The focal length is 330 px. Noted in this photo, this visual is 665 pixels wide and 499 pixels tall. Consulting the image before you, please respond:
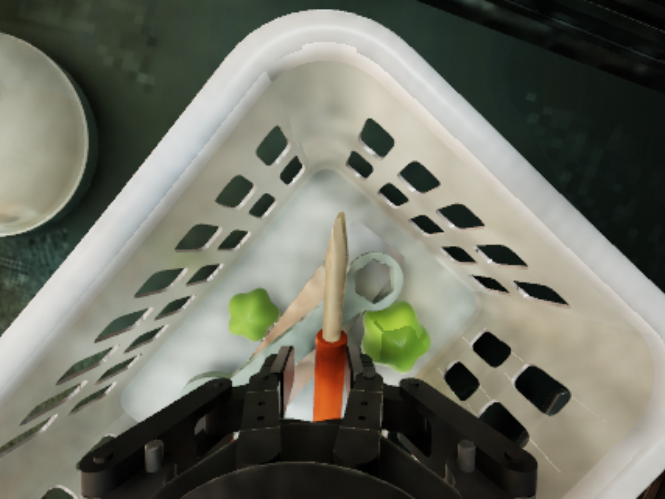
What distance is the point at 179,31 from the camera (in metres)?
0.215

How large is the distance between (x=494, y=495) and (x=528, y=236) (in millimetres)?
80

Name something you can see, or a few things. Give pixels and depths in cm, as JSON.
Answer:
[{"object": "green lobed toy", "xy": [251, 317], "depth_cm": 20.2}, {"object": "white basket", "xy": [608, 420], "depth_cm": 12.5}, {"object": "toy stick", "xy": [329, 364], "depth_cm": 19.3}]

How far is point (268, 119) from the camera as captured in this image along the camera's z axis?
122mm

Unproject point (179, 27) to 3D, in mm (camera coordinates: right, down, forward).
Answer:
(-98, -143, 215)

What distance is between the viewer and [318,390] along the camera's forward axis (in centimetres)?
20.4

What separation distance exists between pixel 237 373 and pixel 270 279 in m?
0.061

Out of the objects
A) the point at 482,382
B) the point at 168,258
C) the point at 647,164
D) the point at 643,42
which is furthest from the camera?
the point at 647,164

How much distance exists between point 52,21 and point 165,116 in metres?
0.092

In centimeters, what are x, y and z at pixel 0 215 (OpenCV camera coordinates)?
(-18.7, -1.9, 18.7)

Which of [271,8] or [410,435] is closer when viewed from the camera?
[410,435]

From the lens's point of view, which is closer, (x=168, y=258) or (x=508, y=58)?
(x=168, y=258)

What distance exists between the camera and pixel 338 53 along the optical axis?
10.3cm

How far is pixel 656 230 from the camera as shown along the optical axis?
23.0 cm

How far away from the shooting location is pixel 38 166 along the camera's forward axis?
18.4 cm

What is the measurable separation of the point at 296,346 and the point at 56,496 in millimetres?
213

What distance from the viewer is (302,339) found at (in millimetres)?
208

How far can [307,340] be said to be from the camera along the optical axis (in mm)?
208
